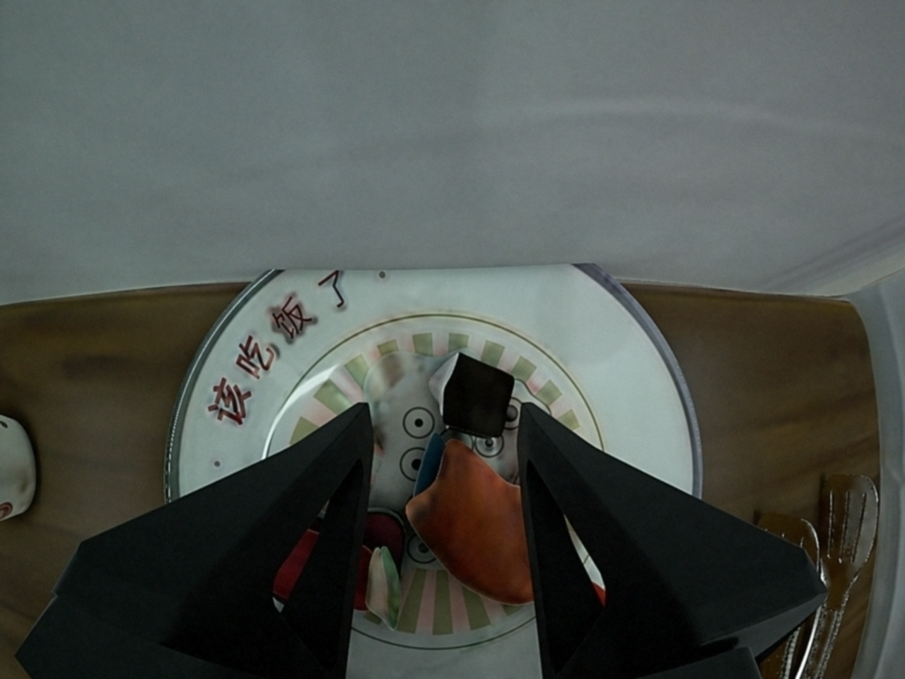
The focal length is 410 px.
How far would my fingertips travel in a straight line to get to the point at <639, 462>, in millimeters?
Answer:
83 mm
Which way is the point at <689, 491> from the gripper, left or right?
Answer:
Right
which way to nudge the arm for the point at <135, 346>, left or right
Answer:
Left
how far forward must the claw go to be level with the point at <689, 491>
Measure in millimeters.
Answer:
7 mm
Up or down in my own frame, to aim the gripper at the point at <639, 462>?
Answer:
Down
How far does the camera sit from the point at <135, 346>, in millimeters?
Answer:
137 mm
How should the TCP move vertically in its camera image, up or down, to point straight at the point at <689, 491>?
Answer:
Down
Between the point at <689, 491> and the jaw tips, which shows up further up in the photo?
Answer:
The jaw tips
